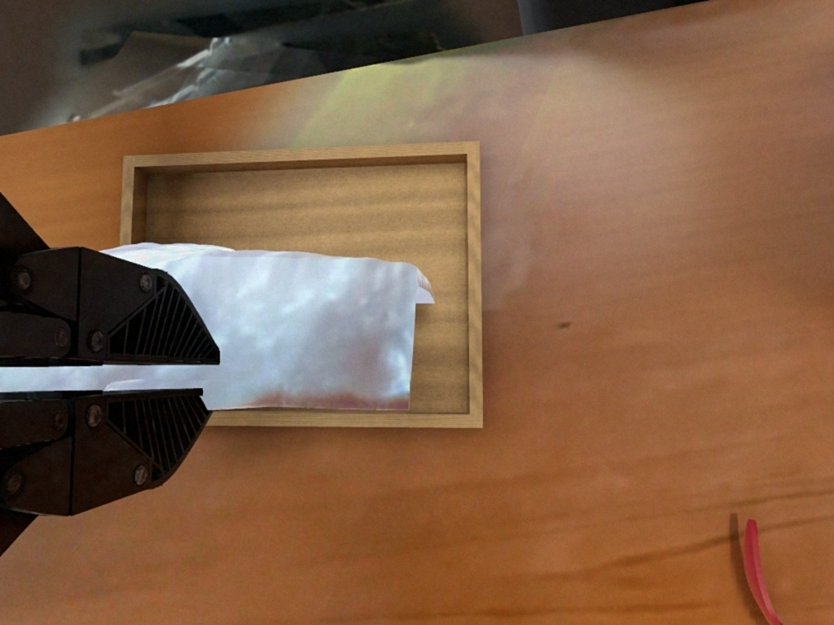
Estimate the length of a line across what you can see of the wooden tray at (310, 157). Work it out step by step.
True span ≈ 23.3 cm
Edges: (123, 165), (469, 152)
Apparent span = √((469 - 123)² + (165 - 152)²) = 346 px
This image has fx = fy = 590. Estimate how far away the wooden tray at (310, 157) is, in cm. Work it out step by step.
Depth = focal length · true span / apparent span = 590 · 23.3 / 346 = 39.7 cm
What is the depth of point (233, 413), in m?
0.376
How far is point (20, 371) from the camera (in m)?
0.200
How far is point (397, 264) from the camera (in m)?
0.197
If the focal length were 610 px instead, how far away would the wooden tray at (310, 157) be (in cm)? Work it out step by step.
Depth = focal length · true span / apparent span = 610 · 23.3 / 346 = 41.1 cm
